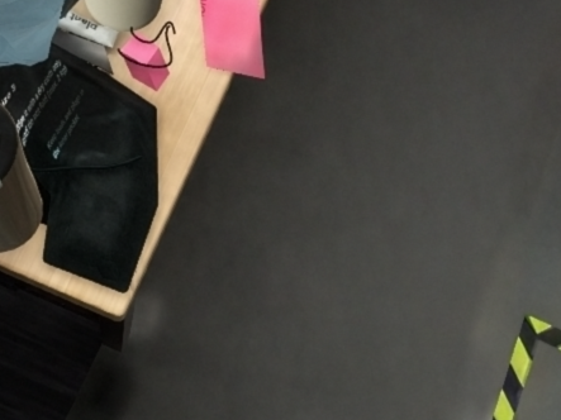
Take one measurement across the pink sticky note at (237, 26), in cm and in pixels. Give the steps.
Physical size ~ 6.0 cm
Opposite edges: (202, 29), (260, 25)
Apparent size = sqrt((260 - 202)**2 + (29 - 25)**2) = 58 px
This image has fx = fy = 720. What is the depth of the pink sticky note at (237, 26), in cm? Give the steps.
Depth = focal length * physical size / apparent size = 720 * 6.0 / 58 = 74.5 cm
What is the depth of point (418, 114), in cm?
187.2
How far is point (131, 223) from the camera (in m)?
0.677
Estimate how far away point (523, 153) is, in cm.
189.2
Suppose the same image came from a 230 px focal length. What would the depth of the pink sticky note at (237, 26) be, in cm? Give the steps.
Depth = focal length * physical size / apparent size = 230 * 6.0 / 58 = 23.8 cm
